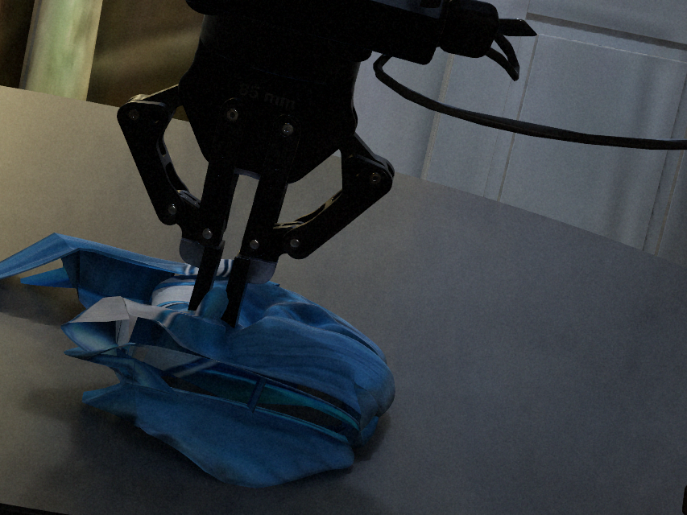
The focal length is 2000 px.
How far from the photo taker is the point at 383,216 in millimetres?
1493

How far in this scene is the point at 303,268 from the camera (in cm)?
124.5

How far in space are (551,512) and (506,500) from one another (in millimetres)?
19

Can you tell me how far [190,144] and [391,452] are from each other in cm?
78.3

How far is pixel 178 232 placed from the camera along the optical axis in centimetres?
127.4

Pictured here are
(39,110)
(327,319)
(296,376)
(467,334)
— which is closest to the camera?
(296,376)

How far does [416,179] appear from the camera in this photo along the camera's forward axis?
1716mm

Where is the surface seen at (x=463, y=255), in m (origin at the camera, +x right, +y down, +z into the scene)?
(0.084, -0.001, 1.406)

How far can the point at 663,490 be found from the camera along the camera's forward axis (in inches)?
36.39

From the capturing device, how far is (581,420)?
3.346 ft

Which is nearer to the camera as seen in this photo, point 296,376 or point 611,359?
point 296,376

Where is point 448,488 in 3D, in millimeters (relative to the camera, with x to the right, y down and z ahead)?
(45, 99, 857)

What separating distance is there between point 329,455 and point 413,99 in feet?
0.51

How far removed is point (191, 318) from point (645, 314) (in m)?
0.51

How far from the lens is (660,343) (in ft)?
4.11

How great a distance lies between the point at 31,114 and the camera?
1.62 m

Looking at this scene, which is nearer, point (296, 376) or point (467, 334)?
point (296, 376)

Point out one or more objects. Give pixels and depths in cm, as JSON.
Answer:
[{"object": "blue kitchen towel", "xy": [130, 341], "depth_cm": 90.4}]
